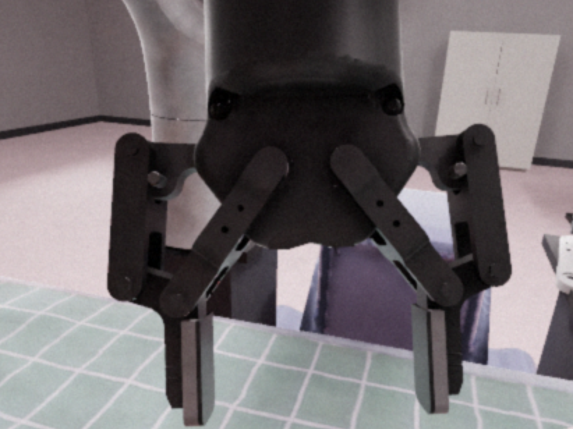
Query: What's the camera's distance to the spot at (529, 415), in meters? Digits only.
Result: 0.279
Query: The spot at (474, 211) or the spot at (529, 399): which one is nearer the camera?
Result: spot at (474, 211)
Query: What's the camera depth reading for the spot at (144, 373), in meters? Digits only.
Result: 0.317
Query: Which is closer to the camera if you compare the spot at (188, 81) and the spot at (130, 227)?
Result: spot at (130, 227)
